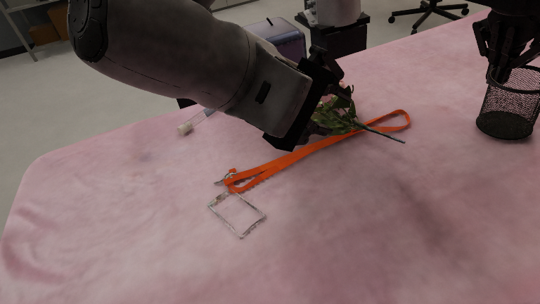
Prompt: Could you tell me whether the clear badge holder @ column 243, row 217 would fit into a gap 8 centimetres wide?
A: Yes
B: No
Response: A

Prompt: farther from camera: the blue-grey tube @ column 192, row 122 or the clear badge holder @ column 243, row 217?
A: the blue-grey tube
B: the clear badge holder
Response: A

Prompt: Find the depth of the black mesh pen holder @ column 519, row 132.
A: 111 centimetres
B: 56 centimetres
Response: B

